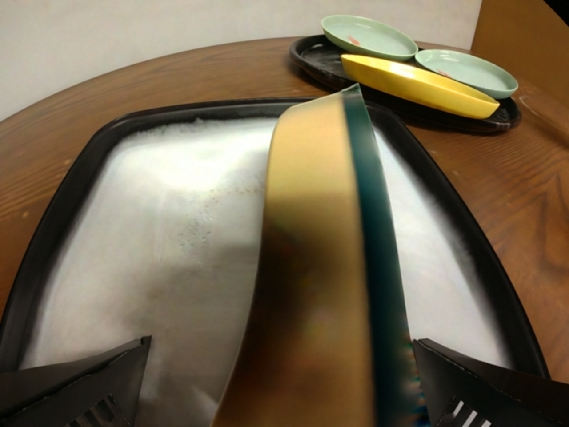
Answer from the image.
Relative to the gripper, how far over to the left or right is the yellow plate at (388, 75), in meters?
0.085 m to the right to line up with the yellow plate at (388, 75).
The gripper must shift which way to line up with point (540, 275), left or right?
Right, that's it.
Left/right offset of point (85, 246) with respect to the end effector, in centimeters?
8.8 cm to the left, roughly.
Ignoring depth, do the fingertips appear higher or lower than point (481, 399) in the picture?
The fingertips are higher in the picture.
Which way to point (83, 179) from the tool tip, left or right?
Looks like left.
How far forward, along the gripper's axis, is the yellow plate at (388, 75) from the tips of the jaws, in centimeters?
Looks like 14.9 cm.
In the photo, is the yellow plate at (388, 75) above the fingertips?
Yes.
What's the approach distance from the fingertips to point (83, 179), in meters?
Still 0.047 m.
